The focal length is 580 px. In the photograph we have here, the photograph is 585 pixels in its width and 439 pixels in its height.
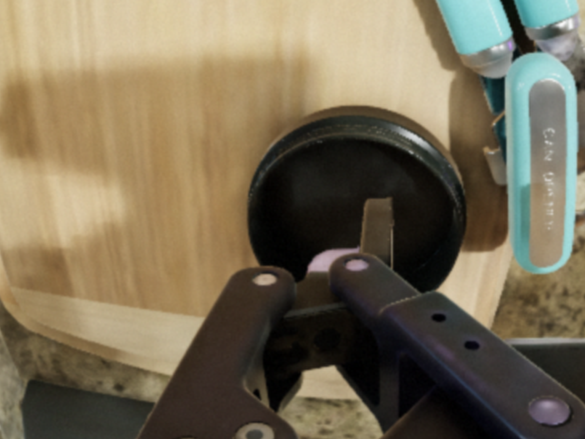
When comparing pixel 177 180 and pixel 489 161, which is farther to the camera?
pixel 177 180

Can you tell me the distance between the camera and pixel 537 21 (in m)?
0.19

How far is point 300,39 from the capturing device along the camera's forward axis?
9.09 inches

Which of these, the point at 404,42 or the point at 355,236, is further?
the point at 355,236

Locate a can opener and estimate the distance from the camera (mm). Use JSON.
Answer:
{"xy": [561, 122], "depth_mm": 183}

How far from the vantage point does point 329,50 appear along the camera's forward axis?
0.758ft

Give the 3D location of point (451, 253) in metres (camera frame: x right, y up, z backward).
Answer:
(0.068, -0.015, -0.244)

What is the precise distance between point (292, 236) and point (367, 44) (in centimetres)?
9.8

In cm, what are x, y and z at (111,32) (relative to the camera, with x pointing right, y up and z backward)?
(-8.3, 8.2, -24.4)

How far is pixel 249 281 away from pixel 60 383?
378 millimetres

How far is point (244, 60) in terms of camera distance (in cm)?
24.0

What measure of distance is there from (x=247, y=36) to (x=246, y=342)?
6.59 inches

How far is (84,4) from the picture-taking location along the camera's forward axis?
0.24m

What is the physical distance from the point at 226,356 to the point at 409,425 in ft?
0.11

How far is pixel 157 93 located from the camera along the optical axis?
0.26 metres

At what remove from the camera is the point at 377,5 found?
0.22 meters

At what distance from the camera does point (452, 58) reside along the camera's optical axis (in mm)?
223

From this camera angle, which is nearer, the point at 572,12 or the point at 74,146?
the point at 572,12
